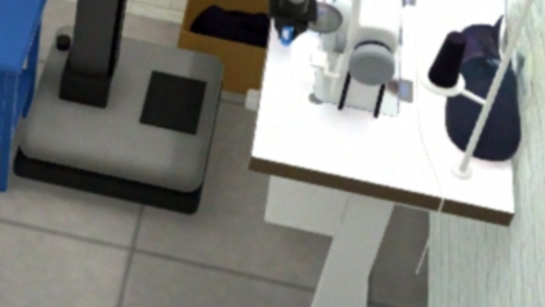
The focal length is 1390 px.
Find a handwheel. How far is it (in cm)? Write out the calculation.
Pixel: (375, 60)
Edge pixels: (372, 35), (372, 85)
Size in pixels = 85 − 35 = 50 px
Physical size ≈ 10.1 cm
Distance = focal length × physical size ÷ size in pixels = 1390 × 10.1 ÷ 50 = 280.8 cm
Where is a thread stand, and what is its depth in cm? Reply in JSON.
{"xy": [459, 172], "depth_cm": 278.0}
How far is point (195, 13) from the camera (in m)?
4.129
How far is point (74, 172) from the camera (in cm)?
354.0
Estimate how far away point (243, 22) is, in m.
3.924
